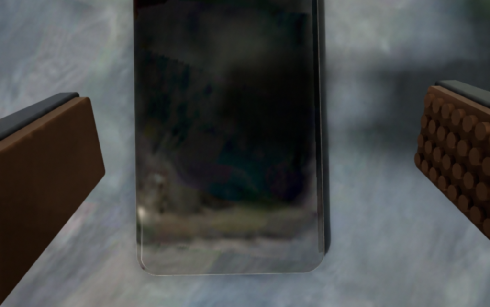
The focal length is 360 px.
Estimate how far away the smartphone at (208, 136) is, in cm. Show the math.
True span ≈ 7.7 cm
Edge pixels: (134, 138), (321, 135)
Span in the image = √((321 − 134)² + (138 − 135)²) = 187 px
Depth = focal length × true span ÷ span in the image = 360 × 7.7 ÷ 187 = 14.8 cm
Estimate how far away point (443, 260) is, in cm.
15.4
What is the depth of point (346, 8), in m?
0.157
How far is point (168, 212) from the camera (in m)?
0.146
